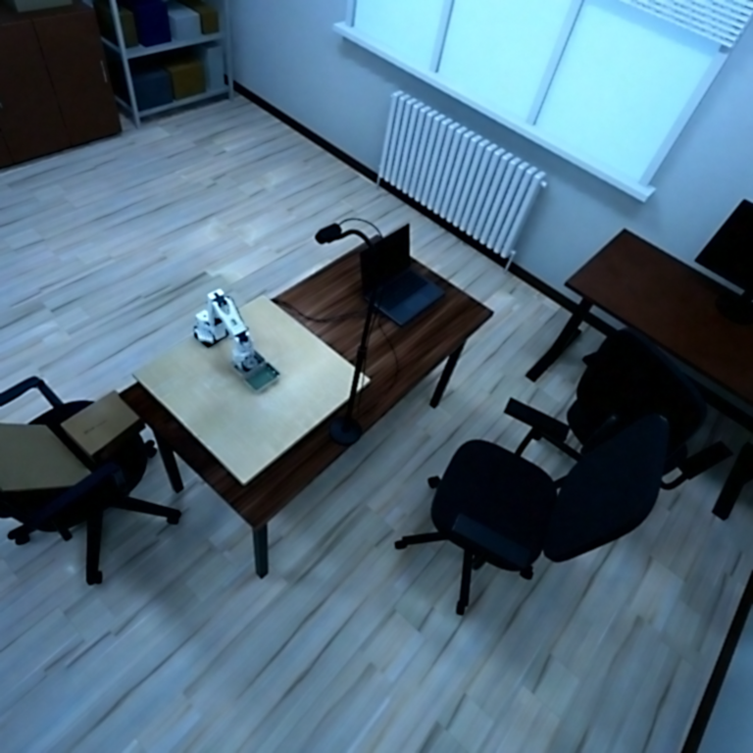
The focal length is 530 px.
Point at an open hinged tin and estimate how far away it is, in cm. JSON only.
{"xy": [261, 376], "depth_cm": 193.2}
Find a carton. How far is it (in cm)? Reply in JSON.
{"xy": [102, 419], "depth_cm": 196.9}
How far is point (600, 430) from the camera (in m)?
2.17
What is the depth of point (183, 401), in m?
1.82
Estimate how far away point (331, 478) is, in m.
2.57
